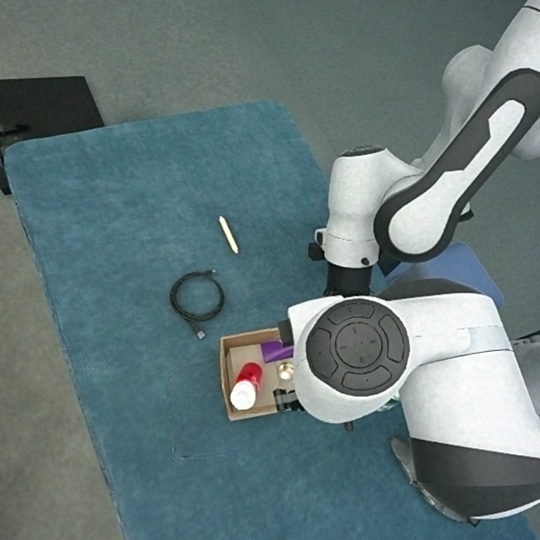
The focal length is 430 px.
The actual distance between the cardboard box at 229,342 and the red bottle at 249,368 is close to 58 mm.
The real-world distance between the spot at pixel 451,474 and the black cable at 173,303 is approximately 686 mm.
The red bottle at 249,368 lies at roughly 743 mm from the camera.
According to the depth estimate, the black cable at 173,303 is 896 mm from the camera.
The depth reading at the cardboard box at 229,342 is 757 mm.
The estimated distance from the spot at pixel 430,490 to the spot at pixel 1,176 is 1923 mm.
